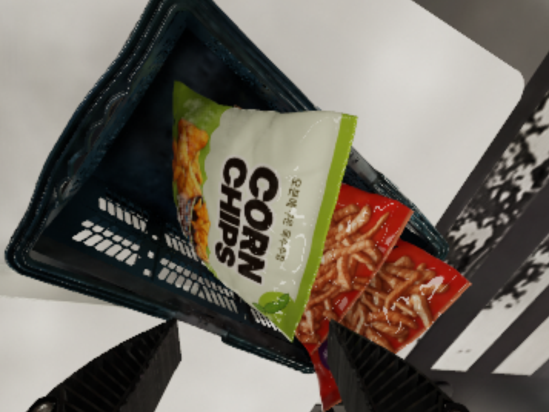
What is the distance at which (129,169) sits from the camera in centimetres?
32.9

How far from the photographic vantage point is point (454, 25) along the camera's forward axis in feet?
3.71

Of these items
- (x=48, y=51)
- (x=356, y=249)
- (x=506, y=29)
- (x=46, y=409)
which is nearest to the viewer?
(x=46, y=409)

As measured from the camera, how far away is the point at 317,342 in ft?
0.90

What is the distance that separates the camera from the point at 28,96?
0.28 m

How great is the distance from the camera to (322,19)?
0.32 meters

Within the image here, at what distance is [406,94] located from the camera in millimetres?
381

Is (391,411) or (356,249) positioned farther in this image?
(356,249)

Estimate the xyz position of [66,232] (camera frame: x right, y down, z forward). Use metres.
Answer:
(-0.166, 0.023, 0.227)

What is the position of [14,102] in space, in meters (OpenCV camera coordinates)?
(-0.251, -0.098, 0.284)

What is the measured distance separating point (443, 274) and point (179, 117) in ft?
0.87

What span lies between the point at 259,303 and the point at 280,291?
27mm

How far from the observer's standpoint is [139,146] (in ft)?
1.06

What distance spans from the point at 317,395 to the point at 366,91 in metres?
0.62

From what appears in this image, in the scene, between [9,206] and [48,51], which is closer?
[48,51]

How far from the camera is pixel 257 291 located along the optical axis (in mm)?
226

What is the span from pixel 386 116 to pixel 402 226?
0.21 m

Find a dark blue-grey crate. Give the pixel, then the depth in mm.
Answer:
(93,142), 174 mm
